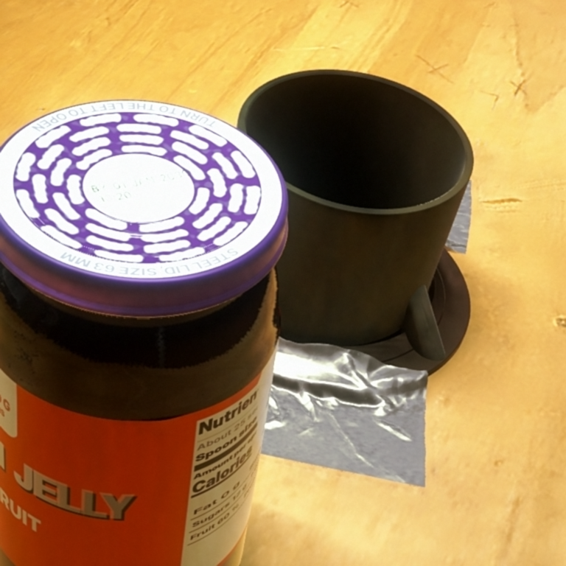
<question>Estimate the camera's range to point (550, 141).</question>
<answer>54.4 centimeters</answer>
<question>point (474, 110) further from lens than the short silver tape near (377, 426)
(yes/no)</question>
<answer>yes</answer>
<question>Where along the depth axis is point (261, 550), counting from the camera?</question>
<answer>36.6 centimeters</answer>
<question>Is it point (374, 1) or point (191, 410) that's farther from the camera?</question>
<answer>point (374, 1)</answer>
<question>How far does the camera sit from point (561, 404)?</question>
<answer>42.6 centimeters</answer>
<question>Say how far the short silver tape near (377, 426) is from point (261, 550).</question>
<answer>6.4 centimeters</answer>
